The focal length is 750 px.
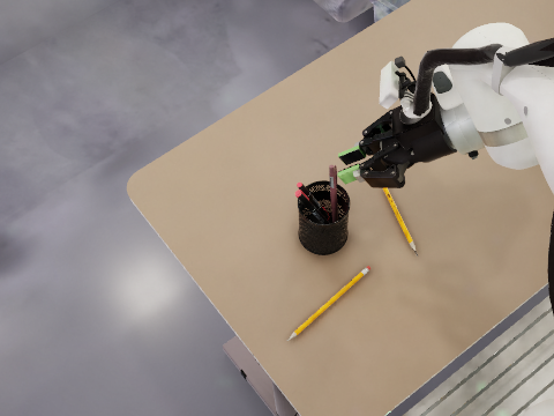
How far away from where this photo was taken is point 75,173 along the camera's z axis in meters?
2.43

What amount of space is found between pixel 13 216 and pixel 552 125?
1.98m

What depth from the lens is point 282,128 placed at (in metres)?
1.38

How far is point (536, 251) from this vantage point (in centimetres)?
123.1

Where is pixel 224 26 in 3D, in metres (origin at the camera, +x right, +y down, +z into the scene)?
(-0.193, -0.667, 2.746)

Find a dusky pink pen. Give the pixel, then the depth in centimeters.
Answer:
(331,168), 115.8 centimeters

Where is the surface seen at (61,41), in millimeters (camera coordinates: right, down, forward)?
(-793, -615, 2743)

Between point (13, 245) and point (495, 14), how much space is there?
1568mm

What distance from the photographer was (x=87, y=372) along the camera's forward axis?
2.08m

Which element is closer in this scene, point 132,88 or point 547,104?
point 547,104

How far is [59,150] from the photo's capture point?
8.152ft

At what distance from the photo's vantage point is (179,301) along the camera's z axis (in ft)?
7.17

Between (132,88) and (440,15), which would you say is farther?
(132,88)

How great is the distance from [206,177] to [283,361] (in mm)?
367

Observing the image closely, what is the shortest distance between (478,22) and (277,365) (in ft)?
2.64

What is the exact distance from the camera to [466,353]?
2.07 meters

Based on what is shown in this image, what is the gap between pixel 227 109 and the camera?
8.349ft

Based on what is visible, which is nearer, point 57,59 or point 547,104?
point 547,104
